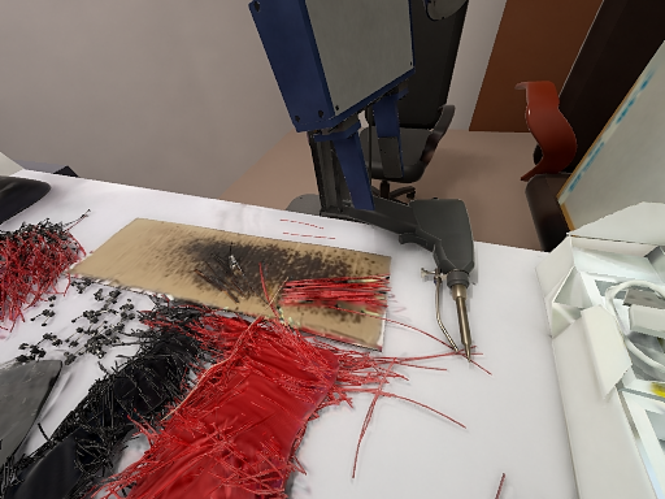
depth at the loose black components seen at x=94, y=347:
9.4 inches
depth at the spot at x=622, y=343:
5.3 inches
the spot at x=114, y=389 distance from lens:
7.9 inches
